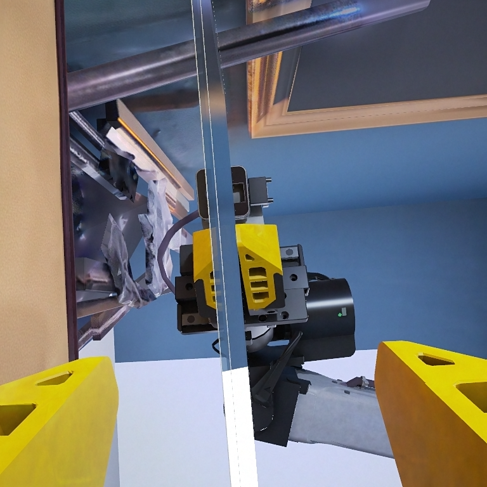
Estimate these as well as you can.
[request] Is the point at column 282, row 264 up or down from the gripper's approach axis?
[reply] In the end effector's frame, pointing straight at the point at column 282, row 264 requires the gripper to move down.
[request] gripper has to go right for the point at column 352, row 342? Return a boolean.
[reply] True
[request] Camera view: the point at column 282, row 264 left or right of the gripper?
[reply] Right for the point at column 282, row 264.
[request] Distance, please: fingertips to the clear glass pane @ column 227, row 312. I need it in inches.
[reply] It's 0.9 inches.
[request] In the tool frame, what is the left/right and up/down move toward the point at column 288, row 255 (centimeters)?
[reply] The sideways and vertical offset from the gripper's axis to the point at column 288, row 255 is 4.2 centimeters right and 10.8 centimeters down.
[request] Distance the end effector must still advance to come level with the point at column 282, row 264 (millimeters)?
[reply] Close to 228 millimeters.
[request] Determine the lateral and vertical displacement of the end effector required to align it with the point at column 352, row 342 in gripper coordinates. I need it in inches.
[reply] Move the gripper 4.2 inches right and 8.1 inches down.
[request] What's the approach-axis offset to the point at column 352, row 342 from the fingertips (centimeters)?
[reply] 23.5 centimeters or so.
